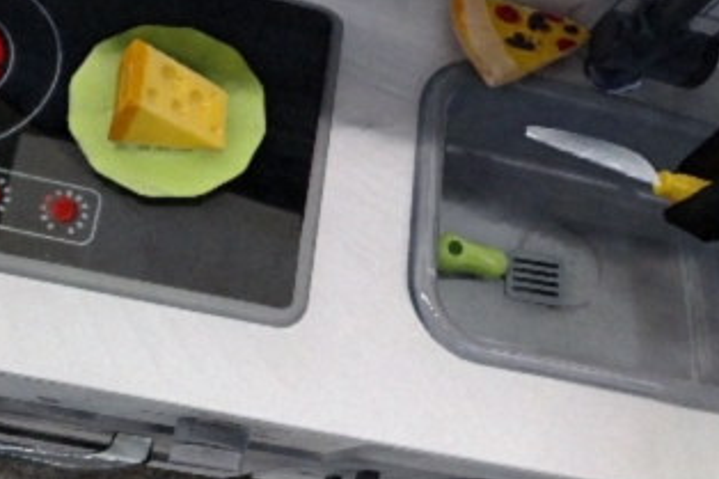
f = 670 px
- How much jaw opening does the cheese wedge located at (x=175, y=106) require? I need it in centimeters.
- 4.1 cm
- Which is farther away in this picture, the cheese wedge located at (x=175, y=106) or the spatula located at (x=456, y=257)?
- The spatula is further away.
